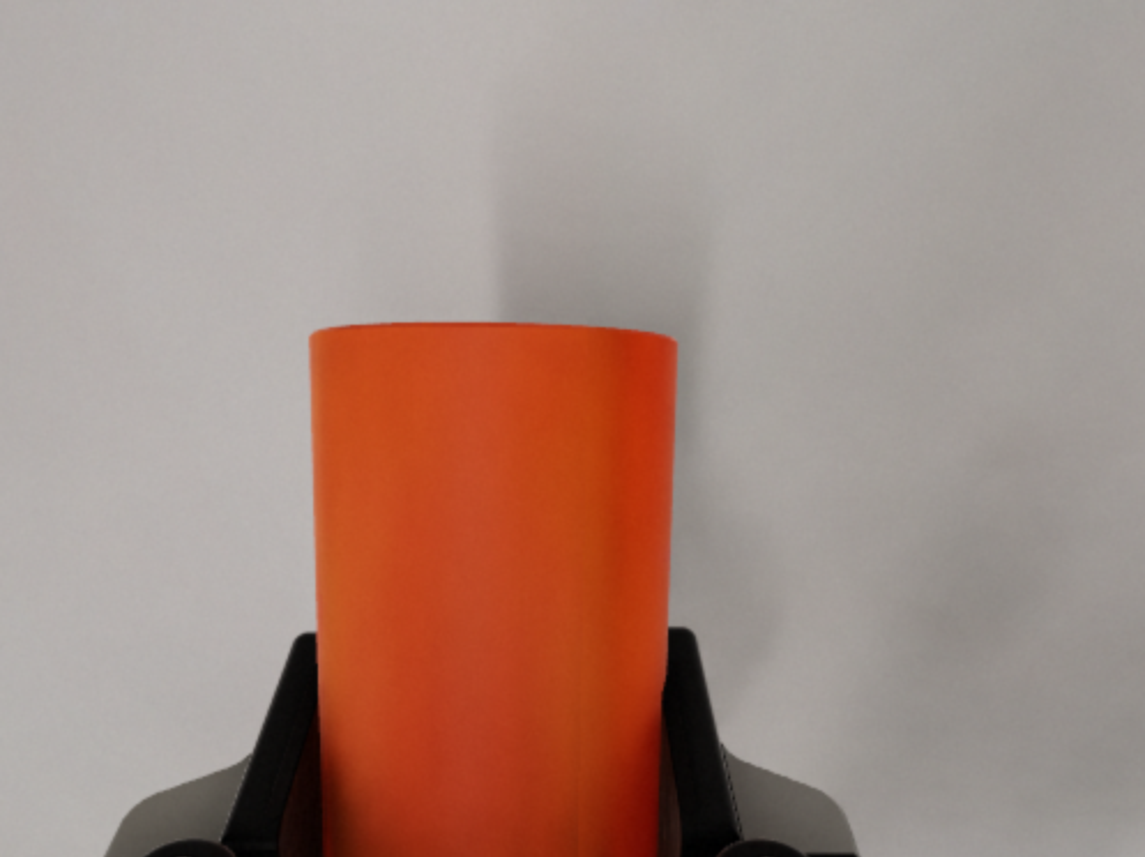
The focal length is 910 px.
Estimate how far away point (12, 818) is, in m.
0.343
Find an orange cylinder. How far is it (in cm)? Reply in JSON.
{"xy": [452, 461], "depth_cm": 9.4}
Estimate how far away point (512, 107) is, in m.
0.179
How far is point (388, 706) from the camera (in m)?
0.100
